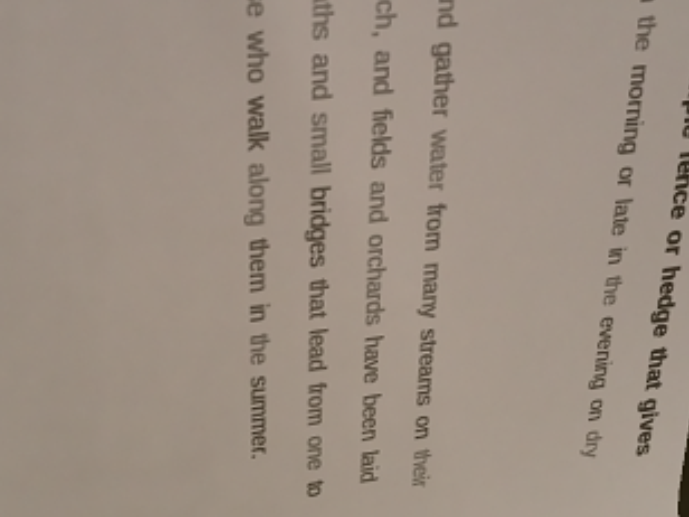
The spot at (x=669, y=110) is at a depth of 7.9 inches.
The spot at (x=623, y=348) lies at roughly 8.6 inches from the camera.
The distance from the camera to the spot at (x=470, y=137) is 7.6 inches.
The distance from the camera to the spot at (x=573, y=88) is 7.7 inches.
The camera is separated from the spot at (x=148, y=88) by 6.9 inches.
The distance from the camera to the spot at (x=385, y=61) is 7.2 inches.
